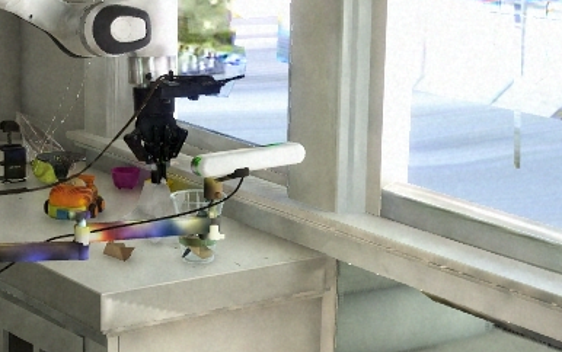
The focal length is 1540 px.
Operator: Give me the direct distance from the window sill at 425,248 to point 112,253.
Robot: Roughly 1.8 ft in a straight line.
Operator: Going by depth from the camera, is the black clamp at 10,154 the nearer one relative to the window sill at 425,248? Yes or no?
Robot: No.
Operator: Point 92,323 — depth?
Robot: Close to 7.9 ft.
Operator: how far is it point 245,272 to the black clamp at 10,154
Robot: It's about 2.5 ft.
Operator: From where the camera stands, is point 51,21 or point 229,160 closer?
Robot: Point 229,160 is in front.
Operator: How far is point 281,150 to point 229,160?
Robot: Looks like 0.3 ft.
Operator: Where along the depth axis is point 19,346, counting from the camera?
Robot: Its depth is about 8.8 ft.
